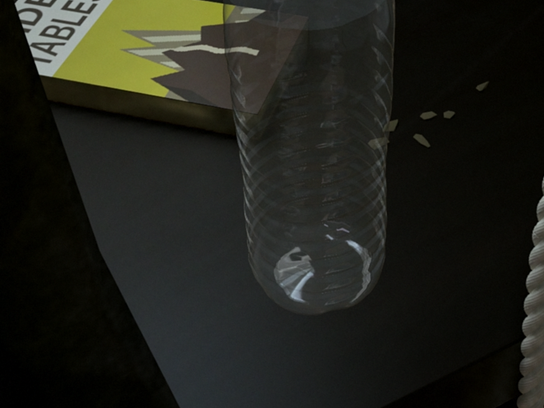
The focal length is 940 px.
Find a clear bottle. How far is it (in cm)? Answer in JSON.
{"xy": [304, 53], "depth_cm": 31.2}
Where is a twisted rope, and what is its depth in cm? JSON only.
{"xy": [541, 277], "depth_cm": 38.1}
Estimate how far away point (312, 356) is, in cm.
40.6
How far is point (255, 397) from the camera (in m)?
0.392
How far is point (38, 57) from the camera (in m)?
0.528
